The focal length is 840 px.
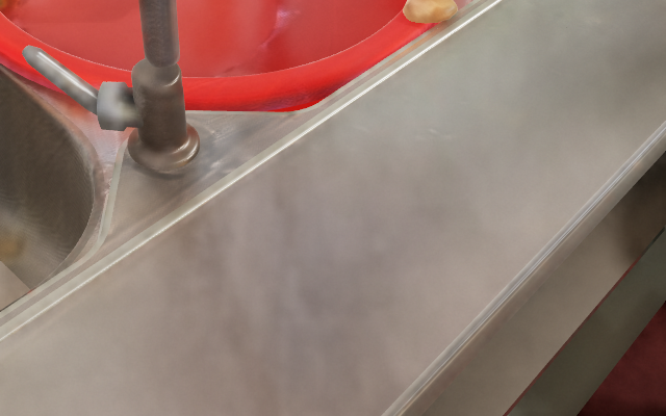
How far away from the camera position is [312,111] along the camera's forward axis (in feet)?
1.668

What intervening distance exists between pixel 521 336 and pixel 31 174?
2.226ft

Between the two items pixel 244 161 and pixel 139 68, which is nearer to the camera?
pixel 139 68

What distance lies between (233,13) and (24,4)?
15.8cm

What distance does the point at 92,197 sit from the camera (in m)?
0.516

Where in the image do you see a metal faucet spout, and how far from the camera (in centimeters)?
(162, 29), 40.3 centimeters

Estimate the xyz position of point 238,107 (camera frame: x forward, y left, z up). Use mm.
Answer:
(526, 59, 63)

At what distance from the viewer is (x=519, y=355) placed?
1.041 metres

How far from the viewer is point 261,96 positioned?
0.527 m

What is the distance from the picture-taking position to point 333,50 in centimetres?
62.8

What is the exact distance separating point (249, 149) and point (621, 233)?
2.799 ft

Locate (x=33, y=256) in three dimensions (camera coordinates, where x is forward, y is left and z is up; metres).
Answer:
(0.624, 0.223, -0.036)

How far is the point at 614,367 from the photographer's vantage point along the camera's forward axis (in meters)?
1.219

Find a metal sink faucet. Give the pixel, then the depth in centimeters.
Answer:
(165, 120), 44.7 centimeters

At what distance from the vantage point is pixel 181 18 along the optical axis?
0.641 meters

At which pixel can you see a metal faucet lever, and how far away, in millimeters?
(113,110), 442 millimeters

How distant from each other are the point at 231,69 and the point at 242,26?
0.173ft

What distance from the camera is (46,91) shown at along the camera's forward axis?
54.1 cm

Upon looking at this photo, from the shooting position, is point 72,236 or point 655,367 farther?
point 655,367

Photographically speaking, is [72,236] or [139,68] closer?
[139,68]
